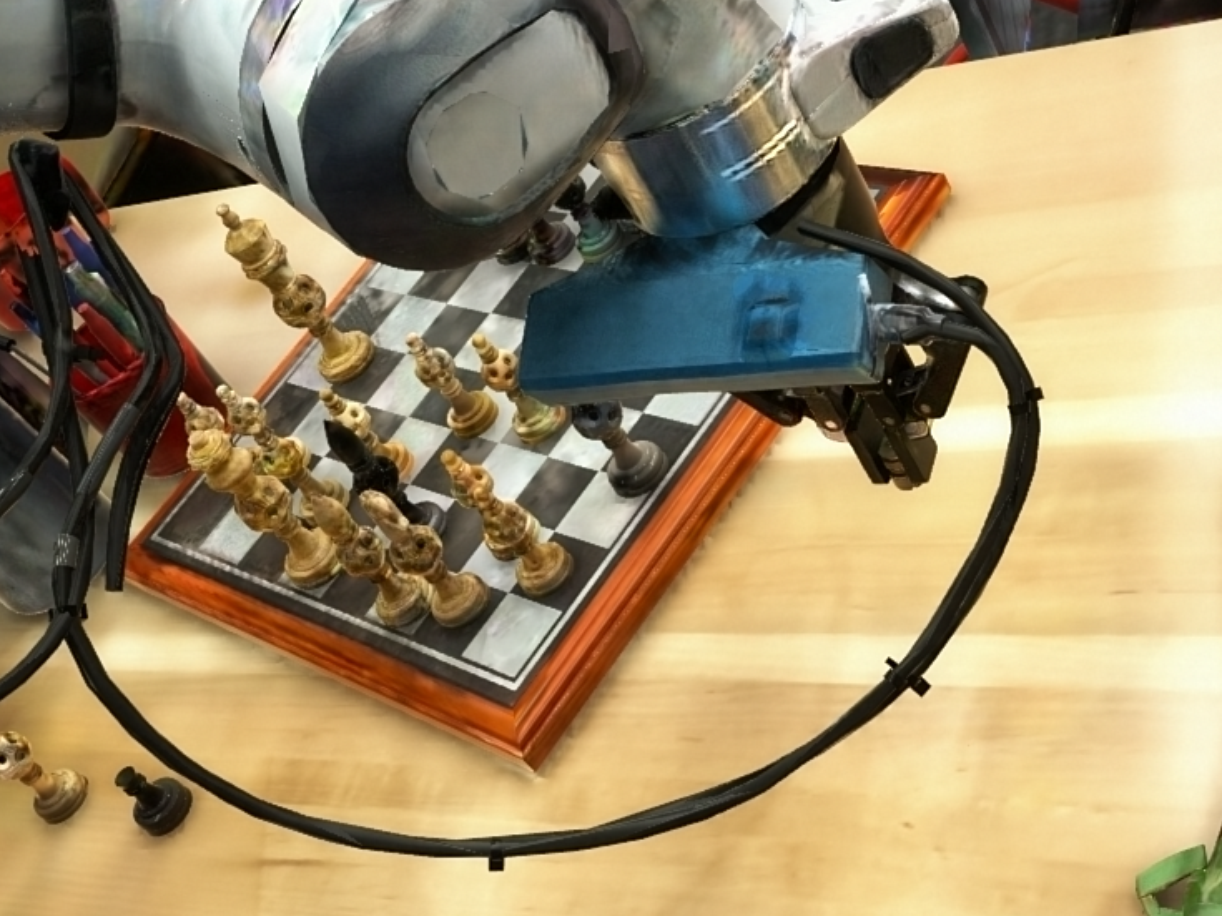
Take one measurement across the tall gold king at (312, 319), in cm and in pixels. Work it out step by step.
True size ≈ 11.8 cm
Endpoints: (223, 222), (361, 373)
Apparent size = √((361 - 223)² + (373 - 222)²) = 205 px
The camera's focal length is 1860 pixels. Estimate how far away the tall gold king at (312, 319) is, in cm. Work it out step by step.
Distance from the camera = focal length × true size / apparent size = 1860 × 11.8 / 205 = 107.1 cm
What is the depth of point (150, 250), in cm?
135.0
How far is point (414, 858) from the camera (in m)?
0.868
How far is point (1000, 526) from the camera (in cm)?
57.9
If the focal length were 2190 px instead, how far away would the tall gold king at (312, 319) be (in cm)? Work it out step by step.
Distance from the camera = focal length × true size / apparent size = 2190 × 11.8 / 205 = 126.1 cm
